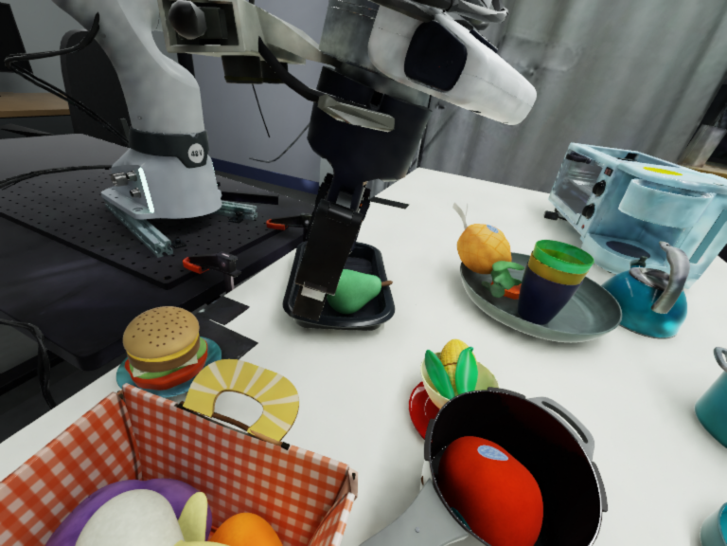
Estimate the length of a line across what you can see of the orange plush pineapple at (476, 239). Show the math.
Physical size ≈ 18.0 cm
Opposite edges: (453, 204), (510, 288)
Size in pixels = √((510 - 453)² + (288 - 204)²) = 102 px
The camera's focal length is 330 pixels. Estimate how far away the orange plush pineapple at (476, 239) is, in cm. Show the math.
Distance from the camera = focal length · physical size / size in pixels = 330 · 18.0 / 102 = 58.2 cm
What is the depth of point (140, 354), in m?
0.32
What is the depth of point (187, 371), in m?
0.35
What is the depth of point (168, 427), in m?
0.23
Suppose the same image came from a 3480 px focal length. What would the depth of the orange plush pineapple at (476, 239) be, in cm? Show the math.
Distance from the camera = focal length · physical size / size in pixels = 3480 · 18.0 / 102 = 614.1 cm
